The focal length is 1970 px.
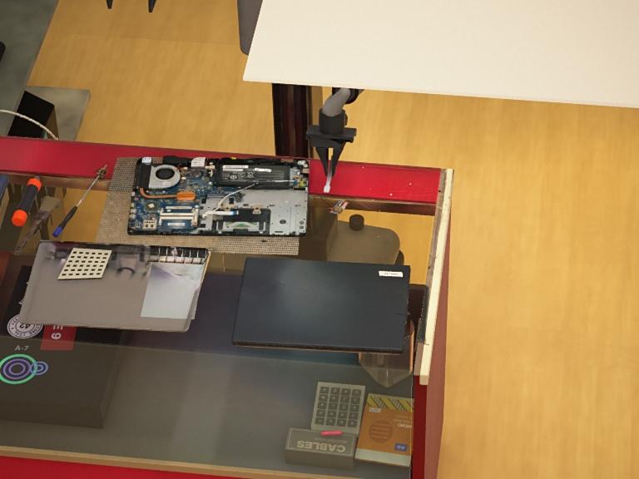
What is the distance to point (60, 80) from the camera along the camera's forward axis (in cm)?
601.6

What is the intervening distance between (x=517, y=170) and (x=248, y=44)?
1.38m

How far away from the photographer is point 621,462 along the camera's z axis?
486.7cm

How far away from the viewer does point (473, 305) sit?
17.308 ft

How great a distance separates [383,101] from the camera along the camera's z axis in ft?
19.40

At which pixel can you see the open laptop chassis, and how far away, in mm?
(168,213), 4248 mm

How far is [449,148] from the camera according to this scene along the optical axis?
5.75 m

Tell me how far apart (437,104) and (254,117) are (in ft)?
1.80

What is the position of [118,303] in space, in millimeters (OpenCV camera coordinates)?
(-415, 132, 4069)

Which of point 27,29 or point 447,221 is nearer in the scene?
point 447,221

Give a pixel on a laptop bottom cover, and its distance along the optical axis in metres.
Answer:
[106,283], 4.113 metres

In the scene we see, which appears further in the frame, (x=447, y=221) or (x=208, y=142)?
(x=208, y=142)

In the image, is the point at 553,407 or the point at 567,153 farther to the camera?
the point at 567,153

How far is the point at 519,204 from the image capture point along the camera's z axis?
556.7cm

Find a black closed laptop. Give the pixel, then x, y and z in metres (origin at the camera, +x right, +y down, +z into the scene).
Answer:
(287, 292), at (-0.066, 0.108, 4.043)

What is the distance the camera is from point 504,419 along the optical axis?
4.98 m

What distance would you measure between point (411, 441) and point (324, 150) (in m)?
0.65

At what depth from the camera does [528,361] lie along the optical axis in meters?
5.12

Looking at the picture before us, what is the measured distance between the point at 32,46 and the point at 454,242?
127.7cm

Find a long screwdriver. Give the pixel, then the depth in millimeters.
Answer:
(57, 232), 4216 millimeters

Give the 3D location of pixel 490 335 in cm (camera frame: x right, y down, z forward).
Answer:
(45.1, 25.3, 519.3)
